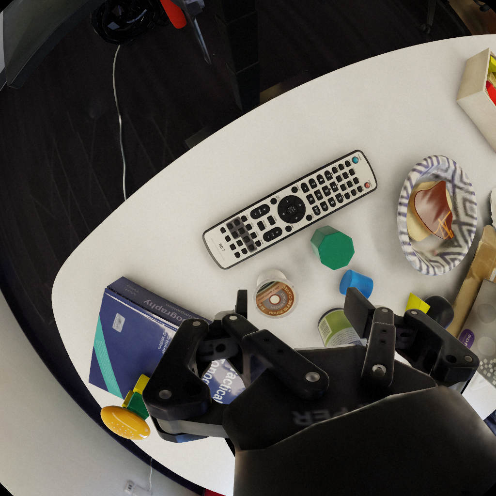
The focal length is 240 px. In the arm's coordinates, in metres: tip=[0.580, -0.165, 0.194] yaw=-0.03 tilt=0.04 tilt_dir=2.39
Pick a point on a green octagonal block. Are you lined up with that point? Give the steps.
Green octagonal block: pixel (323, 241)
Spot straight below the gripper: (282, 258)
Gap right in the image ~ 0.036 m
Gap up in the image ~ 0.028 m
Image right, in the arm's axes = (cos(yaw), sin(yaw)) = (cos(-0.03), sin(-0.03)) = (1.000, -0.030)
Image up, in the arm's axes = (-sin(yaw), cos(yaw)) = (0.030, 1.000)
Move = gap right * image right + gap up * image up = 0.036 * (1.000, -0.030) + 0.028 * (0.030, 1.000) = (0.037, 0.027) m
New position = tip + move = (0.580, -0.165) + (0.037, 0.027) = (0.617, -0.138) m
Distance to move = sqrt(0.037**2 + 0.027**2) = 0.046 m
Lined up (within 0.02 m)? 0.046 >= 0.02, so no
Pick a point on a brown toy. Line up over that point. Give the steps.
Brown toy: pixel (440, 218)
Spot straight below the gripper: (282, 258)
Gap right in the image ~ 0.209 m
Gap up in the image ~ 0.058 m
Image right, in the arm's axes = (cos(yaw), sin(yaw)) = (cos(-0.03), sin(-0.03)) = (1.000, -0.030)
Image up, in the arm's axes = (-sin(yaw), cos(yaw)) = (0.030, 1.000)
Move = gap right * image right + gap up * image up = 0.209 * (1.000, -0.030) + 0.058 * (0.030, 1.000) = (0.211, 0.052) m
New position = tip + move = (0.580, -0.165) + (0.211, 0.052) = (0.791, -0.113) m
Distance to move = sqrt(0.211**2 + 0.052**2) = 0.217 m
Lined up before the move (within 0.02 m)? 0.217 >= 0.02, so no
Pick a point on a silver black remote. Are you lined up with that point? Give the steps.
Silver black remote: pixel (278, 208)
Spot straight below the gripper: (282, 258)
Gap right in the image ~ -0.009 m
Gap up in the image ~ 0.059 m
Image right, in the arm's axes = (cos(yaw), sin(yaw)) = (cos(-0.03), sin(-0.03)) = (1.000, -0.030)
Image up, in the arm's axes = (-sin(yaw), cos(yaw)) = (0.030, 1.000)
Move = gap right * image right + gap up * image up = -0.009 * (1.000, -0.030) + 0.059 * (0.030, 1.000) = (-0.007, 0.059) m
New position = tip + move = (0.580, -0.165) + (-0.007, 0.059) = (0.573, -0.106) m
Distance to move = sqrt((-0.007)**2 + 0.059**2) = 0.059 m
Lined up (within 0.02 m)? 0.059 >= 0.02, so no
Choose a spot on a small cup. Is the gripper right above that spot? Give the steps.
Small cup: pixel (275, 295)
Spot straight below the gripper: (282, 258)
Gap right in the image ~ -0.011 m
Gap up in the image ~ -0.027 m
Image right, in the arm's axes = (cos(yaw), sin(yaw)) = (cos(-0.03), sin(-0.03)) = (1.000, -0.030)
Image up, in the arm's axes = (-sin(yaw), cos(yaw)) = (0.030, 1.000)
Move = gap right * image right + gap up * image up = -0.011 * (1.000, -0.030) + (-0.027) * (0.030, 1.000) = (-0.012, -0.027) m
New position = tip + move = (0.580, -0.165) + (-0.012, -0.027) = (0.568, -0.192) m
Distance to move = sqrt((-0.012)**2 + (-0.027)**2) = 0.030 m
Lined up (within 0.02 m)? 0.030 >= 0.02, so no
